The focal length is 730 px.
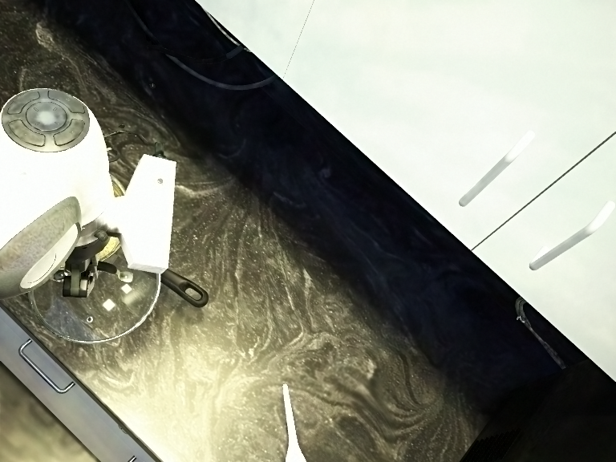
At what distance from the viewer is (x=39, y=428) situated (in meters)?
1.82

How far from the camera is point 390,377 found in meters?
1.18

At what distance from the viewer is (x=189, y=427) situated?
1069mm

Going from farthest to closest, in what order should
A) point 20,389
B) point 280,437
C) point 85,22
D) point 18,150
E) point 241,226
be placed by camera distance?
point 20,389 → point 85,22 → point 241,226 → point 280,437 → point 18,150

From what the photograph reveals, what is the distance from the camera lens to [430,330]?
123.7cm

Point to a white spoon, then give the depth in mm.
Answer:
[293, 447], 1091 mm

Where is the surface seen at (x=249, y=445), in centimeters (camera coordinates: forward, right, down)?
(108.2, -8.7, 32.0)

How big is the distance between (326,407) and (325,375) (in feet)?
0.17

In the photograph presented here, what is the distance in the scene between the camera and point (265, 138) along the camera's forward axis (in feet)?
4.28

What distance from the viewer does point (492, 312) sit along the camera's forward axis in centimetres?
128.4

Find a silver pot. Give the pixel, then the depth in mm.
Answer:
[172, 279], 1027 mm

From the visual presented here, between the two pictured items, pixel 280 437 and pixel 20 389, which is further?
pixel 20 389

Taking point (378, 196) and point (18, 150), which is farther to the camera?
point (378, 196)

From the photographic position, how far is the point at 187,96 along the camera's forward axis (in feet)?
4.26

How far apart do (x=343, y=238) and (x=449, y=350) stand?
263mm

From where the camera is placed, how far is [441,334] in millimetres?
1240

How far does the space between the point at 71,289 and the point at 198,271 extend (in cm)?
37.7

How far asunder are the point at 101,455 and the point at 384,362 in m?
0.81

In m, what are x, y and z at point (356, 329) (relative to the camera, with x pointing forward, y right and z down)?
(1.202, 0.080, 0.163)
